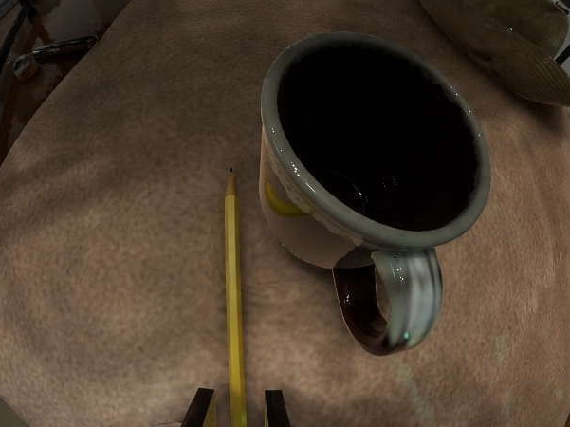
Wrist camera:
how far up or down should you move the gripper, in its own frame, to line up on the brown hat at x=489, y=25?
Up by 0.260 meters.
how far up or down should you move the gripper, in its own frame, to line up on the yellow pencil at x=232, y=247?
Up by 0.071 meters.
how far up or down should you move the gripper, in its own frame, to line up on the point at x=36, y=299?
Up by 0.034 meters.
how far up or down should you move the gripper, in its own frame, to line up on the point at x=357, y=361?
Up by 0.009 meters.
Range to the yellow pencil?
0.135 meters.
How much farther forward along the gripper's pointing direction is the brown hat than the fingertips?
0.012 meters.
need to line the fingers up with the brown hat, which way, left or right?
Right.
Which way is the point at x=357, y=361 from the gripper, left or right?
Right.
